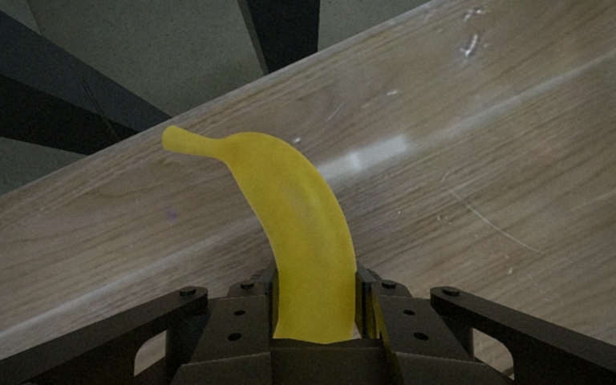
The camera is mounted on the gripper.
The range from the camera to the yellow toy banana at 284,176 is 9.0 centimeters.
The range from the camera to the spot at pixel 435,182 is 18.6 centimeters.
The range from the camera to the spot at pixel 205,118 is 19.0 centimeters.
The range from the camera to the spot at pixel 496,4 is 19.3 centimeters.
The range from the camera to the spot at pixel 276,172 is 9.0 centimeters.
